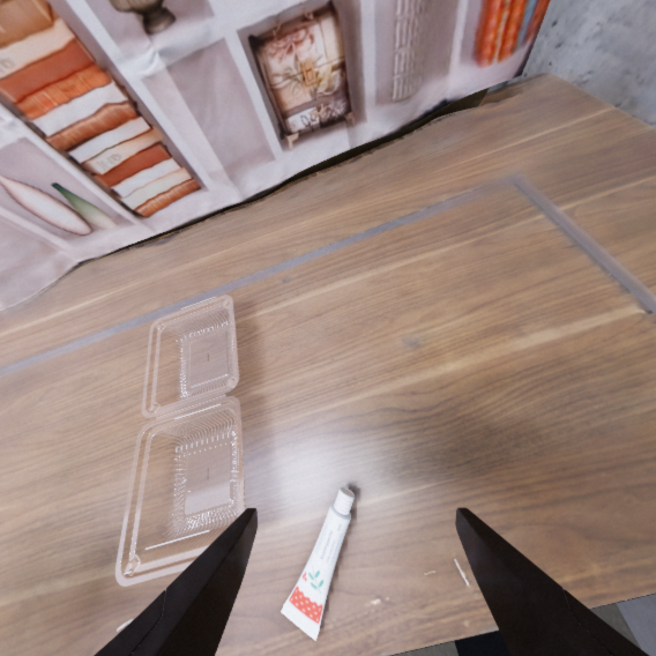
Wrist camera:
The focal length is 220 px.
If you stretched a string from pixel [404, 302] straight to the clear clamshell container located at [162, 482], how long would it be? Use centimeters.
Approximately 39.1 cm
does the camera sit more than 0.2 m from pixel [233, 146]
Yes
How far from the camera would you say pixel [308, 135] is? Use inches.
Approximately 16.8 in
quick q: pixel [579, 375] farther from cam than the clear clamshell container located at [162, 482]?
No
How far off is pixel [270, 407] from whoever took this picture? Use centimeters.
Approximately 29.5 cm
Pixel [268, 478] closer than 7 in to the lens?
No
